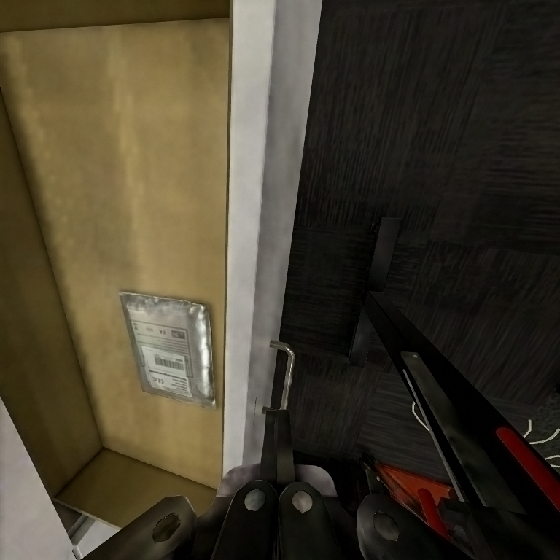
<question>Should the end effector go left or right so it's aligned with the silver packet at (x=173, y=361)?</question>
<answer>left</answer>
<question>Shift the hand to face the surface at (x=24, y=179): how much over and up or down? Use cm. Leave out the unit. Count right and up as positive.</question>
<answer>[-33.8, +22.4]</answer>
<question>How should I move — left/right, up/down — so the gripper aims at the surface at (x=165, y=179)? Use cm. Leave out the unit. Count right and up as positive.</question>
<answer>[-12.8, +20.1]</answer>
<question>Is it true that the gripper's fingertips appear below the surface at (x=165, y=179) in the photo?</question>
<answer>yes</answer>
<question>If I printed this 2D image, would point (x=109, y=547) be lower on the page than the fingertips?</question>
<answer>yes</answer>
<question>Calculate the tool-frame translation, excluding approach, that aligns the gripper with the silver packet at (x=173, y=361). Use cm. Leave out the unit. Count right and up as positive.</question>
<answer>[-15.6, -2.3]</answer>
